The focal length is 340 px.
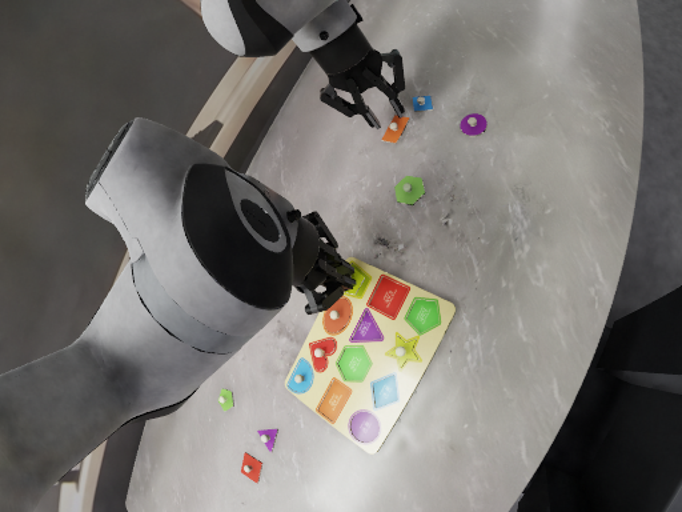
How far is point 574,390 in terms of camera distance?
300mm

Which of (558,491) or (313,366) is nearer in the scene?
(313,366)

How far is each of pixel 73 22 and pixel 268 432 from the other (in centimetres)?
73.8

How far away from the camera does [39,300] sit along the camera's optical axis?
0.435 metres

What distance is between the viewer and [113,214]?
17.4cm

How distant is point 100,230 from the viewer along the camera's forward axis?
505 millimetres

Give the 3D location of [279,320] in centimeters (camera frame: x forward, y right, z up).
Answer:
(54.2, -10.1, -10.5)

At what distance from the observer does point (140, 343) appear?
0.556 feet

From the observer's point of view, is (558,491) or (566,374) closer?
(566,374)

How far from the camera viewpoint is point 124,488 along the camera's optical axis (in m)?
0.664

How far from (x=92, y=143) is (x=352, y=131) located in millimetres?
458

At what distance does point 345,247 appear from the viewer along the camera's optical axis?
51.6 cm

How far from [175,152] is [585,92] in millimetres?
532

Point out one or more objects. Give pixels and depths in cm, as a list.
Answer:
- puzzle board (360, 391): 42.9 cm

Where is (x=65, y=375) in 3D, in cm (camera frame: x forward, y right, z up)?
(14.1, -15.6, -6.8)

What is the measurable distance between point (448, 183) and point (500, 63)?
0.246m

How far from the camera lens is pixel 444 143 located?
0.478 meters

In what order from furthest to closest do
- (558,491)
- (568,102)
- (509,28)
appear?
1. (558,491)
2. (509,28)
3. (568,102)
